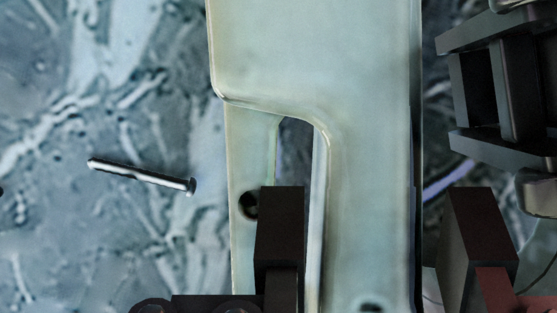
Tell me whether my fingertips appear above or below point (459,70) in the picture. Below
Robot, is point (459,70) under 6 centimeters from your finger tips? Yes
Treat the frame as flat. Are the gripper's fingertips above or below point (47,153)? Below
